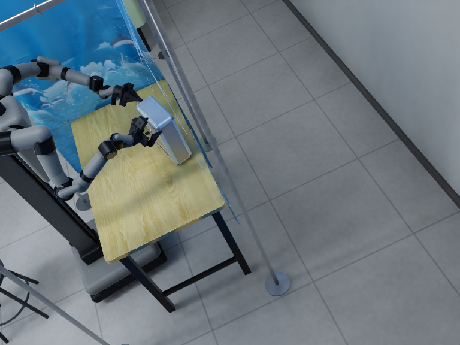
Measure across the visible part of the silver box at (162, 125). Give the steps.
Real size ≈ 34.7 cm
Edges: (146, 98), (183, 161)
Apparent size = √((183 - 146)² + (161 - 98)²) = 73 px
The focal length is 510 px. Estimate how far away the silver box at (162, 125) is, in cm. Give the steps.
Distance from the camera = focal length × real size / apparent size = 510 × 34.7 / 73 = 242.4 cm
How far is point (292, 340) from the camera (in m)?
2.60
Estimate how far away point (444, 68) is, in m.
2.28
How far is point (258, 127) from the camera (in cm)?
351.6
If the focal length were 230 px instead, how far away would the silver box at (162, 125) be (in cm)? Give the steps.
Distance from the camera = focal length × real size / apparent size = 230 × 34.7 / 73 = 109.3 cm
